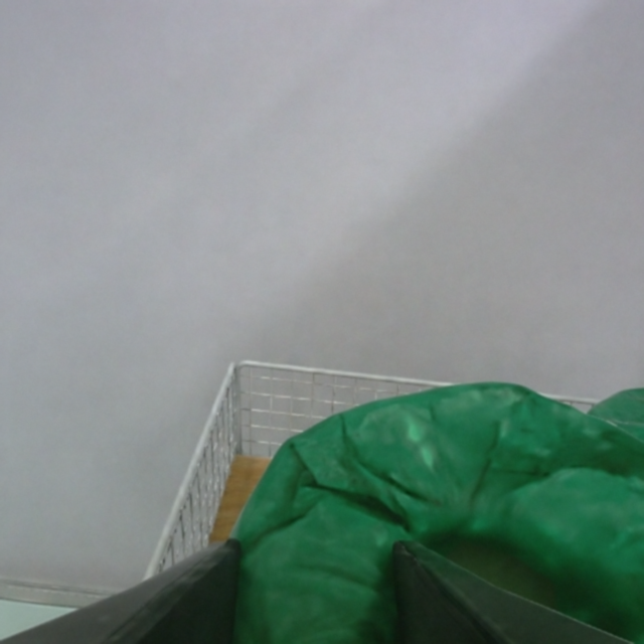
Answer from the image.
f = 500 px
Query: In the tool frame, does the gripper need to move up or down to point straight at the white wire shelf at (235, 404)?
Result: down
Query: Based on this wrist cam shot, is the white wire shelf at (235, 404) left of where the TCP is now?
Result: yes
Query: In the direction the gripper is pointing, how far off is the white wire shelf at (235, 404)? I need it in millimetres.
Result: 191
